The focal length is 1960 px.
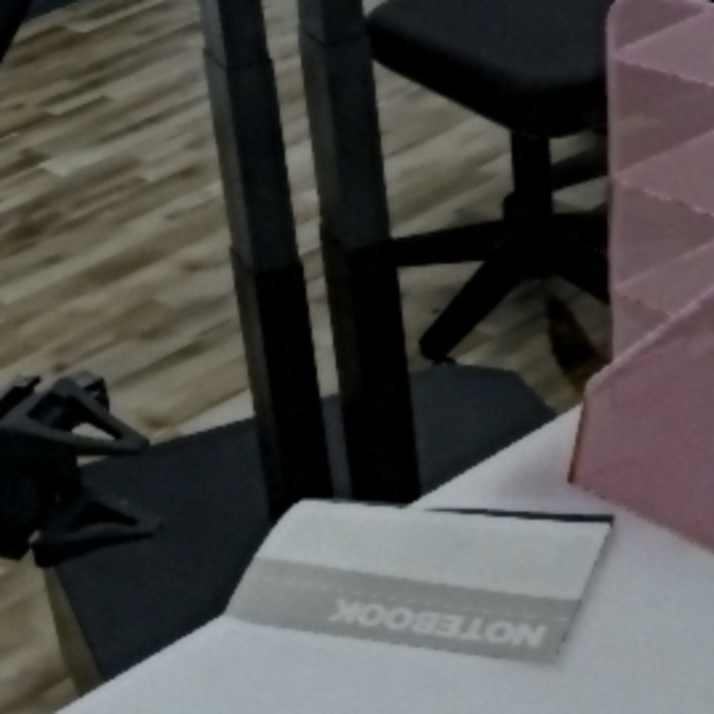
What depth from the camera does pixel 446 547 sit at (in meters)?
1.148

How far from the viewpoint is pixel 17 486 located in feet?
3.831

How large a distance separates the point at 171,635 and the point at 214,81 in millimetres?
560

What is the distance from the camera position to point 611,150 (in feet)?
3.879

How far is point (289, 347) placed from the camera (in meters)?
1.914

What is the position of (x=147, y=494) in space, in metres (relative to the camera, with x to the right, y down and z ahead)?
(-0.237, 0.156, 2.208)

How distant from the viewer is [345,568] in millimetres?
1137

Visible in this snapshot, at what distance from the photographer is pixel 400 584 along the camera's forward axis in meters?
1.120

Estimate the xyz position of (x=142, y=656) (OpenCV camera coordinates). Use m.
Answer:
(-0.214, 0.300, 1.940)

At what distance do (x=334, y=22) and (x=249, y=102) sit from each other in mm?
105

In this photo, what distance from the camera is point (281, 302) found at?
1.890m

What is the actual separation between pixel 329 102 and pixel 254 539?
522mm

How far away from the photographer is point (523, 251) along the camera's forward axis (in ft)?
9.476

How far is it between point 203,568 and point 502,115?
0.800 metres

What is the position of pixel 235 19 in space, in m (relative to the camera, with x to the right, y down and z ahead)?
(-0.109, -0.300, 1.757)

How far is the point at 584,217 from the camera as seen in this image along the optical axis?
296.4 centimetres
